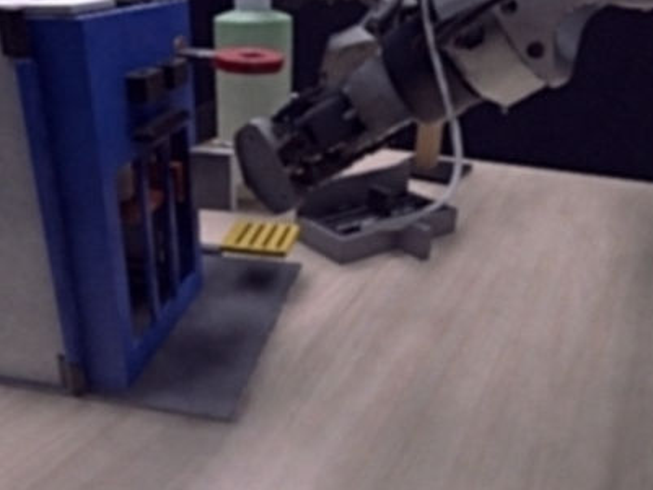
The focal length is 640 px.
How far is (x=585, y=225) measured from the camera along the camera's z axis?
67.2 centimetres

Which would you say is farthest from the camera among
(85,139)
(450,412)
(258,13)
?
(258,13)

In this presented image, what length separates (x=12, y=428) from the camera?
1.136 ft

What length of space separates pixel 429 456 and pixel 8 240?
0.854 feet

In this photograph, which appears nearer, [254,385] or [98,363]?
[98,363]

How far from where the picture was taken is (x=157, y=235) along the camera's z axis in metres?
0.48

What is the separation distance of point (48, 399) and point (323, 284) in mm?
239

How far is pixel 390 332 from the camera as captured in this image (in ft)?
1.53

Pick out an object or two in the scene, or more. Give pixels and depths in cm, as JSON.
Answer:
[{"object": "dark grey slotted tray", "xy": [376, 202], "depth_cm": 61.0}, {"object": "white box-shaped stand", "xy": [43, 85], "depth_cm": 30.4}]

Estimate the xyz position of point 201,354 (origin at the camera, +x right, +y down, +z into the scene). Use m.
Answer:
(-0.084, 0.073, 0.418)

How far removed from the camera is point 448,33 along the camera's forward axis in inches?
10.63

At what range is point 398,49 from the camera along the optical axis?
341 millimetres

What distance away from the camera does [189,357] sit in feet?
1.36

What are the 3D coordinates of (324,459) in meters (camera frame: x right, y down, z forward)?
(-0.001, 0.115, 0.341)

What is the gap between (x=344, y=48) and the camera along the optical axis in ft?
1.61

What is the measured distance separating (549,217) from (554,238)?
58 millimetres

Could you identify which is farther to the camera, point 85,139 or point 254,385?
point 254,385

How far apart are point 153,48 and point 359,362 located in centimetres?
23.5
